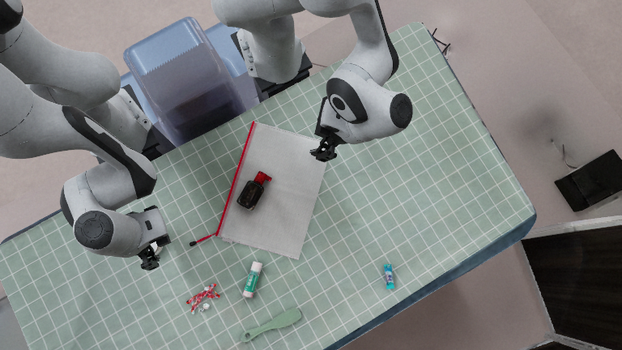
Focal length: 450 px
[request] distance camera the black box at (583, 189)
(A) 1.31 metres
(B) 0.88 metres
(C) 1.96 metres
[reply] C
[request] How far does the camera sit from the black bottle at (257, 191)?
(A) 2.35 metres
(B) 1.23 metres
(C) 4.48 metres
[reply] B
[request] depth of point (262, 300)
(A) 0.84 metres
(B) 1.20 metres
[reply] B
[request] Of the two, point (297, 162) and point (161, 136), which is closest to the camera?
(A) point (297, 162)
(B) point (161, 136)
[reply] A
